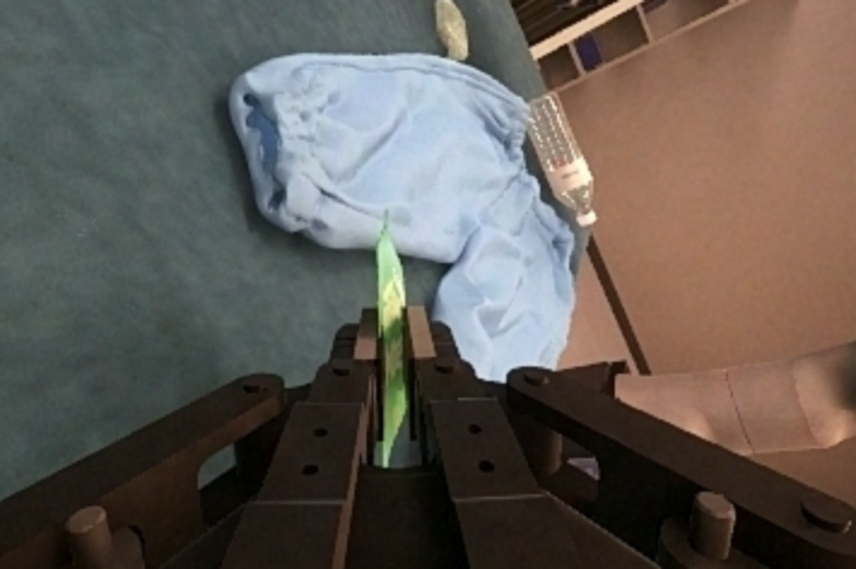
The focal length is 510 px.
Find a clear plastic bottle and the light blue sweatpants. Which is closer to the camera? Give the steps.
Clear plastic bottle: pixel (570, 179), depth ≈ 82.3 cm
Light blue sweatpants: pixel (509, 256), depth ≈ 52.7 cm
Depths: 52.7 < 82.3
Closer: light blue sweatpants
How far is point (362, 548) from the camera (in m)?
0.067
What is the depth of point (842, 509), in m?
0.068
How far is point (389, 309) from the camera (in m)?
0.145
